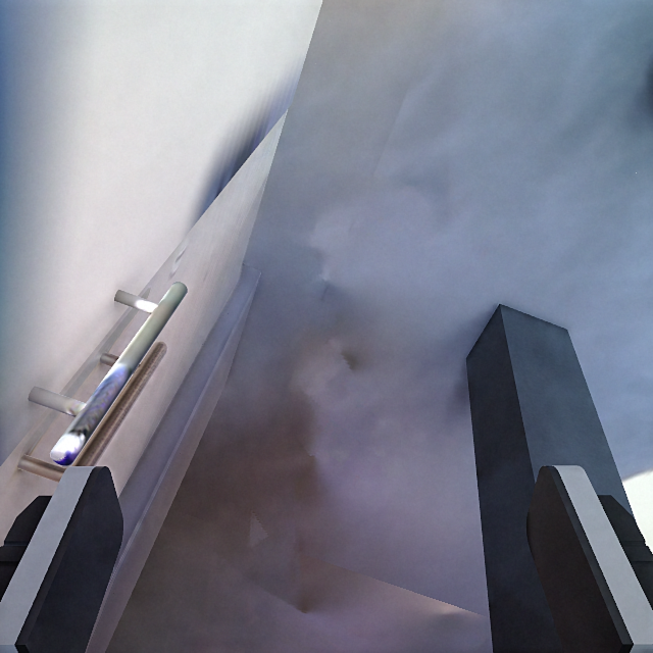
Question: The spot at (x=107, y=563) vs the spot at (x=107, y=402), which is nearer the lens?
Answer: the spot at (x=107, y=563)

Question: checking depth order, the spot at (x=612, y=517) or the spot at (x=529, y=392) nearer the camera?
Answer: the spot at (x=612, y=517)

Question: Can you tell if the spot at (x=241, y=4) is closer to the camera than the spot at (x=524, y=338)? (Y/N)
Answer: Y

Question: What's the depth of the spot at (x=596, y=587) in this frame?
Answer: 0.094 metres

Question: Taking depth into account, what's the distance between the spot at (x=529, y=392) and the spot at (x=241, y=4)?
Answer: 0.707 metres

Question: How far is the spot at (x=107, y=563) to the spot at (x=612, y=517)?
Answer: 0.096 metres

